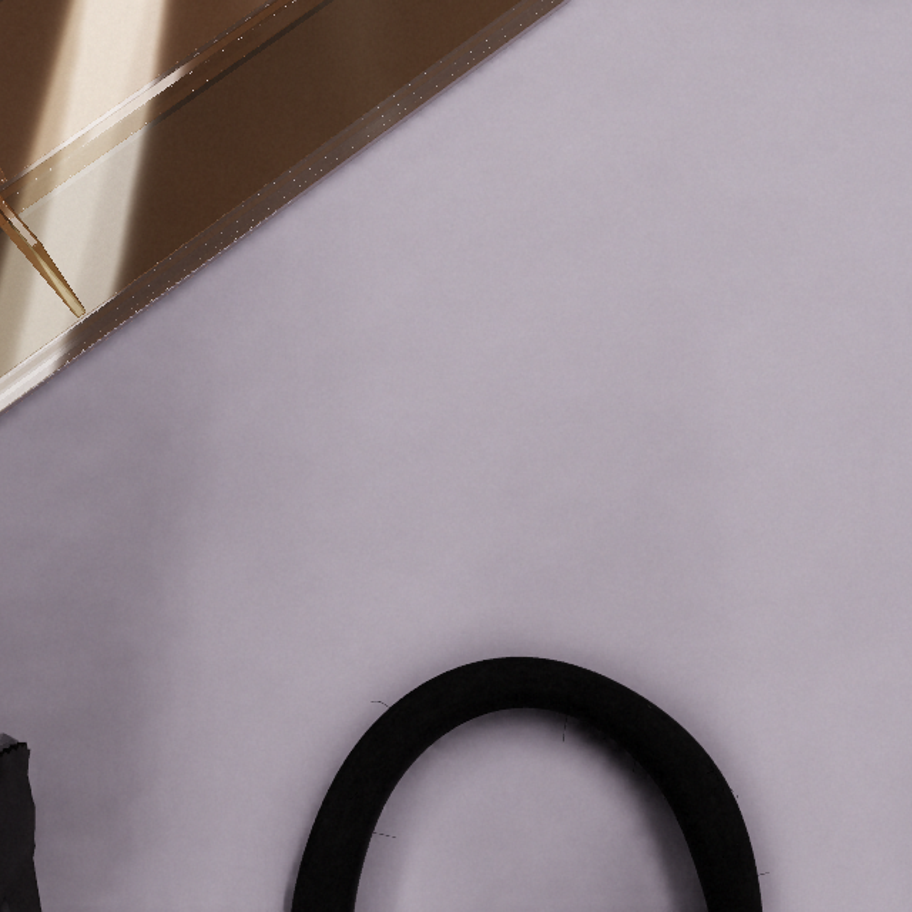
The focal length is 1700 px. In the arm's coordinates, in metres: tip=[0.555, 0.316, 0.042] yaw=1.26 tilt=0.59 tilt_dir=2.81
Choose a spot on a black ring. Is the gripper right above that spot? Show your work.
Black ring: at (644, 731)
Going straight down, the gripper lands at: (517, 905)
Error right in the picture ≈ 0.012 m
Error up in the picture ≈ 0.015 m
Picture right, in the arm's axes = (cos(yaw), sin(yaw)) = (cos(1.26), sin(1.26)) = (0.306, 0.952)
Picture up, in the arm's axes = (-sin(yaw), cos(yaw)) = (-0.952, 0.306)
Move = error right · picture right + error up · picture up = 0.012 · (0.306, 0.952) + 0.015 · (-0.952, 0.306) = (-0.011, 0.016) m
Target = tip + move = (0.555, 0.316) + (-0.011, 0.016) = (0.544, 0.332) m
Distance to move = √((-0.011)² + 0.016²) = 0.019 m
Lined up (within 0.02 m)? 0.019 < 0.02, so yes
